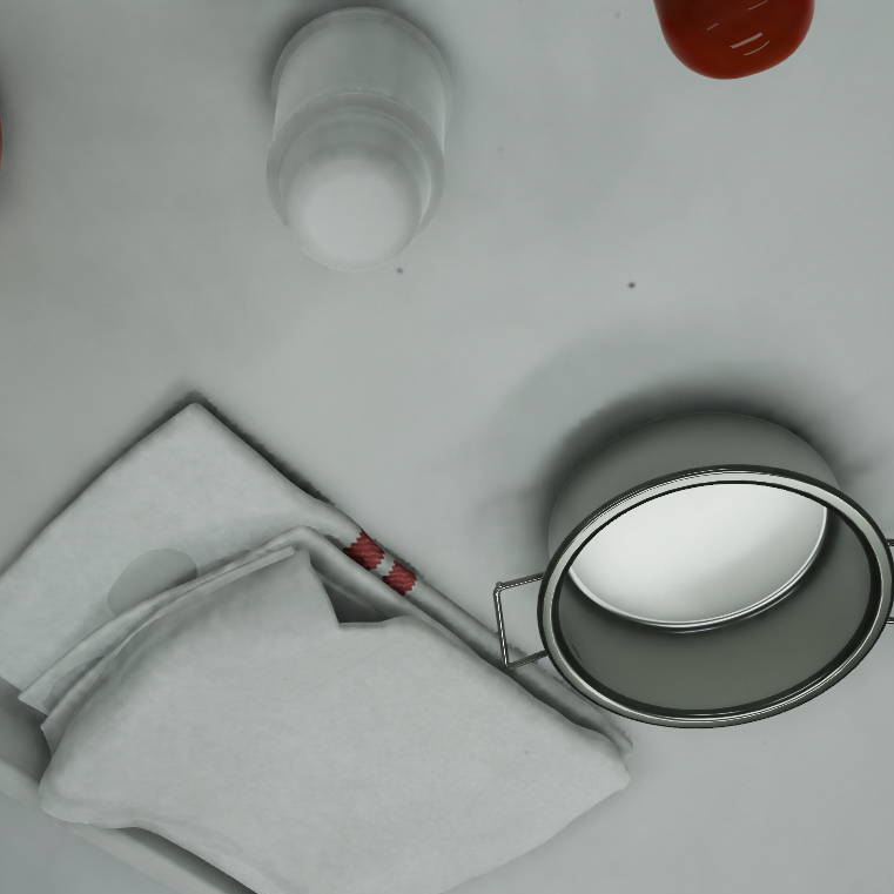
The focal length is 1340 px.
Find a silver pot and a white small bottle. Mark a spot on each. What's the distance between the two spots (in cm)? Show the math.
Silver pot: at (665, 611), depth ~ 43.1 cm
White small bottle: at (367, 208), depth ~ 27.9 cm
Gap in the image plane ~ 14.3 cm
Depth gap = 43.1 - 27.9 = 15.2 cm
Total distance = sqrt(gap in the image plane**2 + depth gap**2) = sqrt(14.3**2 + 15.2**2) = 20.9 cm
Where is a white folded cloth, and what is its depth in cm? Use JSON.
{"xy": [259, 703], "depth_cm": 43.7}
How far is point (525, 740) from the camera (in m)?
0.44
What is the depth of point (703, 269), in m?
0.36
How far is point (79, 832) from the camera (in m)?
0.48
